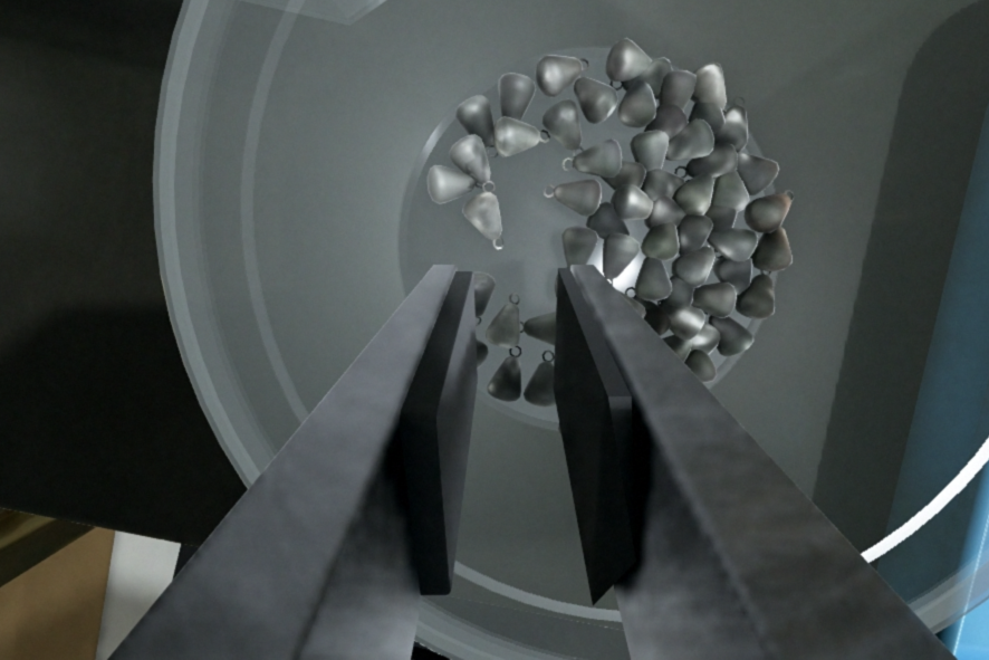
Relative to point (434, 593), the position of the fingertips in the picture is higher.
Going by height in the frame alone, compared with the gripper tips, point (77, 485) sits lower.
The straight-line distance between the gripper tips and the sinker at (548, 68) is 6.2 cm.
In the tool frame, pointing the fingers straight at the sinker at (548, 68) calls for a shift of 0.9 cm right and 4.8 cm up.
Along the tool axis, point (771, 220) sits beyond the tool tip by 2.8 cm.
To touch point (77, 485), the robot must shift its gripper 11.9 cm left, 5.6 cm down and 2.0 cm forward.
